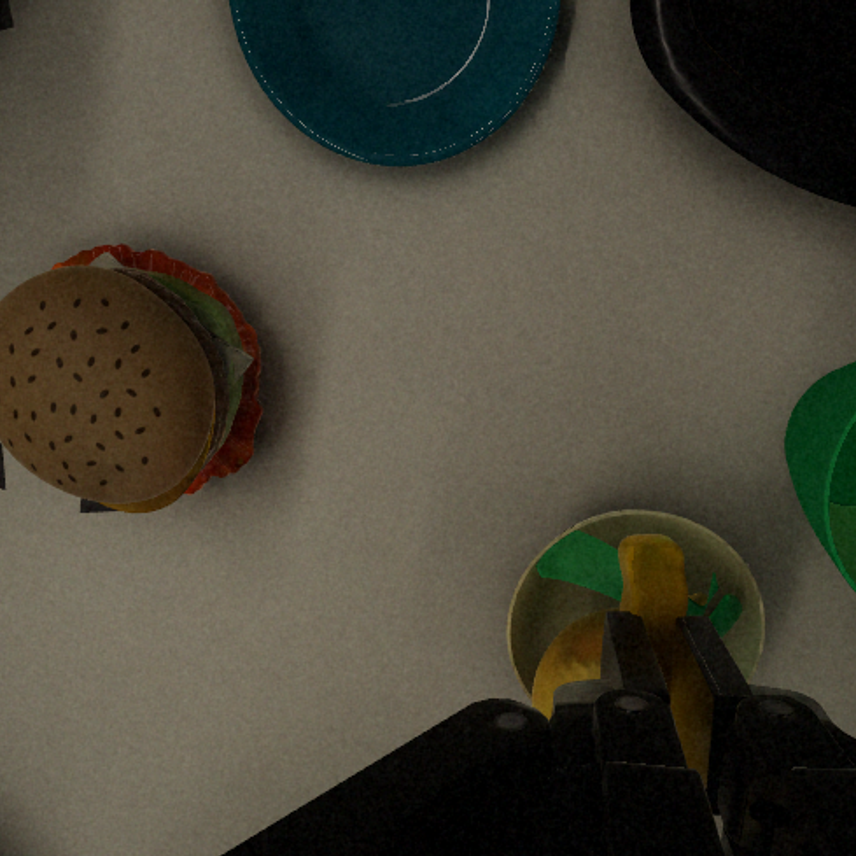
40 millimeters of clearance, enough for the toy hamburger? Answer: No
